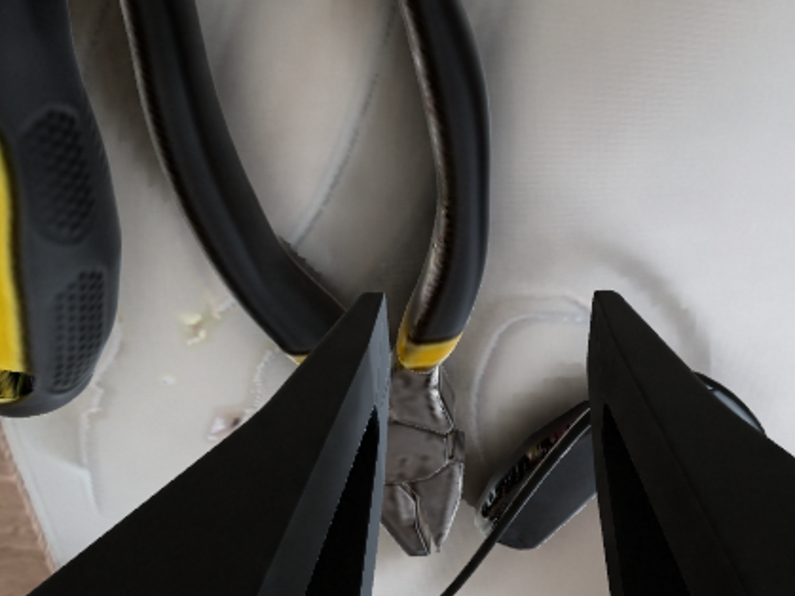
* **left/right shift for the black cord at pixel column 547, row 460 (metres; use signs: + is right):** +0.012
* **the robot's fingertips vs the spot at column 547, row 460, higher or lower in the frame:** higher
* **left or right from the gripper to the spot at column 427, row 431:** left
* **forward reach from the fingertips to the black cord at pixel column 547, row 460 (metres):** 0.023
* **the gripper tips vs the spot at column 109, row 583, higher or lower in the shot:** higher
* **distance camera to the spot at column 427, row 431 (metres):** 0.170
